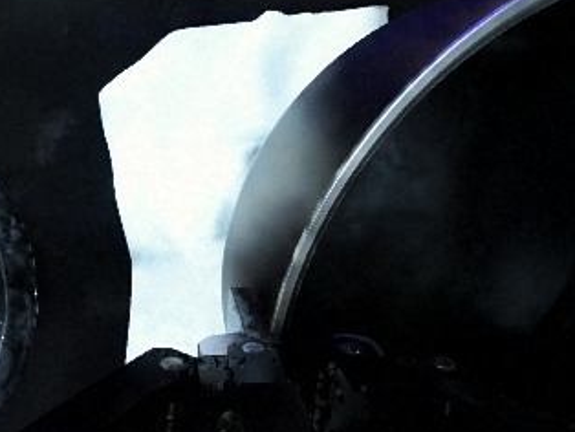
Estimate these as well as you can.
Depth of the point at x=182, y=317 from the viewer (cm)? 26.2 cm
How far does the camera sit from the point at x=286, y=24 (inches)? 9.8 in
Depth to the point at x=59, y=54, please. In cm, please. 22.6 cm
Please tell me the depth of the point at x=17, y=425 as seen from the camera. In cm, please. 24.9 cm
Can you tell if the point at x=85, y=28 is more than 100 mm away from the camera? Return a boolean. True
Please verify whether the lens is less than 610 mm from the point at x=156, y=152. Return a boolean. True
